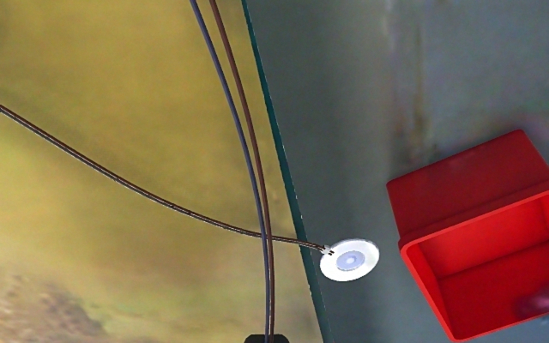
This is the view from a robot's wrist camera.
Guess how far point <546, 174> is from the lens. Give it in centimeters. 104 cm or so.
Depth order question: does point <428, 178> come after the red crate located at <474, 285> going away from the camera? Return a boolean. false
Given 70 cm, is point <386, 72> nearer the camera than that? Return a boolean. false
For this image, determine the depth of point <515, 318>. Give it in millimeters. It's 1319 mm away.
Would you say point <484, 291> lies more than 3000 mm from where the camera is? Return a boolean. false
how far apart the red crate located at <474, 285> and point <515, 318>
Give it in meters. 0.12 m or so.
